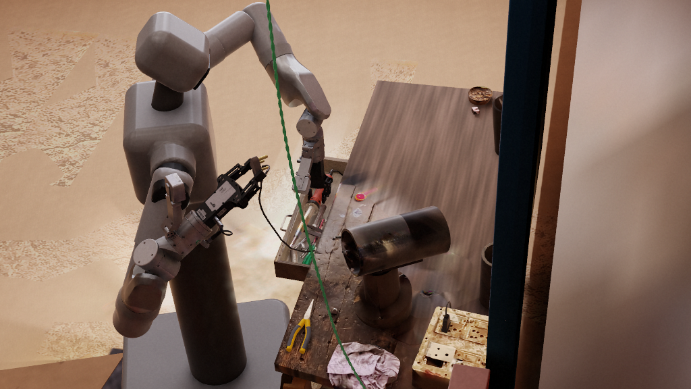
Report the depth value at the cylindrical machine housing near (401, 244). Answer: roughly 2.22m
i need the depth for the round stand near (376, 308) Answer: roughly 2.34m
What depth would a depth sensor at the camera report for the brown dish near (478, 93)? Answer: roughly 3.00m
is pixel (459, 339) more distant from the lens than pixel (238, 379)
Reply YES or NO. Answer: NO
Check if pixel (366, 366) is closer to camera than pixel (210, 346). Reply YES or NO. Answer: YES
